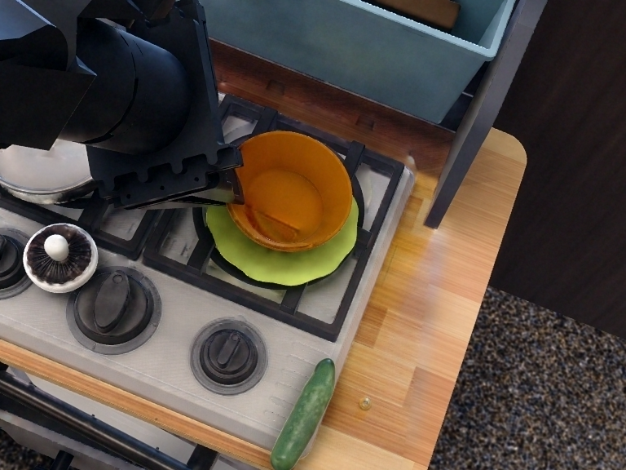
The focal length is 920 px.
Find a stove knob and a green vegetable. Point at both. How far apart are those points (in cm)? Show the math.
Stove knob: pixel (108, 299), depth ≈ 56.0 cm
Green vegetable: pixel (303, 410), depth ≈ 54.8 cm
Offset across the image ≈ 13.6 cm
Depth offset = 56.0 − 54.8 = 1.2 cm
Distance = √(offset across the image² + depth offset²) = √(13.6² + 1.2²) = 13.7 cm
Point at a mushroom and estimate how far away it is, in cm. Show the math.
Position in the image: (63, 259)
Edges: (35, 283), (86, 232)
Apparent size = √((86 − 35)² + (283 − 232)²) = 72 px
True size ≈ 4.4 cm
Depth = focal length × true size ÷ apparent size = 920 × 4.4 ÷ 72 = 56.2 cm
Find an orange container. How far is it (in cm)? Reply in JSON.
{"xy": [285, 189], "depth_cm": 58.4}
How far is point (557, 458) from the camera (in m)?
1.124
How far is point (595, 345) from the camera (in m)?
1.189
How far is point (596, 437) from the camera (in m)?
1.140
